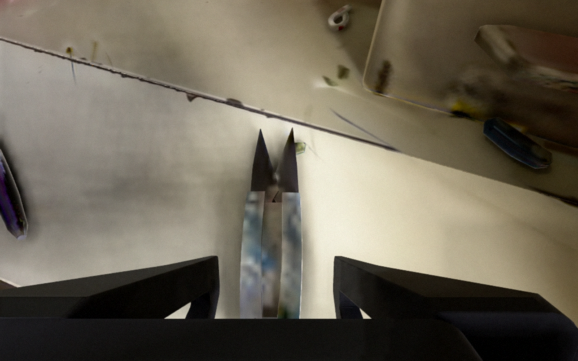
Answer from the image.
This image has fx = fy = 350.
Could you say whether the thread snips seen at (266, 267) or the small dark elongated block seen at (521, 149) is closer to the end effector tips? Format: JSON
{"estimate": "thread snips"}

Camera distance of the point at (493, 131)? Answer in millimetres. Format: JSON
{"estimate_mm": 172}

Left or right of the claw is the point at (360, 254)? Format: JSON
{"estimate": "right"}

For the next grasp on the point at (554, 0), shift left or shift right? Format: JSON
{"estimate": "right"}

Would you say the point at (493, 131) is left or right of the gripper? Format: JSON
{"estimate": "right"}

If the gripper moves 10 mm in the direction it points, is it still short of the point at (360, 254), or not? Format: JSON
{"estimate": true}

